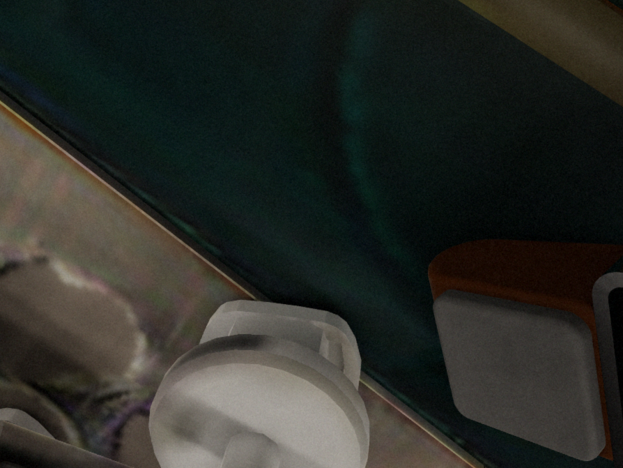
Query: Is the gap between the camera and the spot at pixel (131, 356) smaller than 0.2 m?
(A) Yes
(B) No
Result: (A) Yes
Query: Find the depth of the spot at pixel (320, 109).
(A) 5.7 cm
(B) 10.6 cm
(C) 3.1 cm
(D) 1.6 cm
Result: (B) 10.6 cm
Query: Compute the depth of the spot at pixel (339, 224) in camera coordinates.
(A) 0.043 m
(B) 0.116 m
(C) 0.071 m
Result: (B) 0.116 m
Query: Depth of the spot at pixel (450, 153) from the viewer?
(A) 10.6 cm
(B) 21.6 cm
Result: (A) 10.6 cm
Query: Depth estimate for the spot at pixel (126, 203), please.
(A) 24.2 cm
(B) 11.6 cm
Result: (B) 11.6 cm
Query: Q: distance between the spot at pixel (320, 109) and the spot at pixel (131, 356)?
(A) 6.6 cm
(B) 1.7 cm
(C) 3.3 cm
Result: (A) 6.6 cm
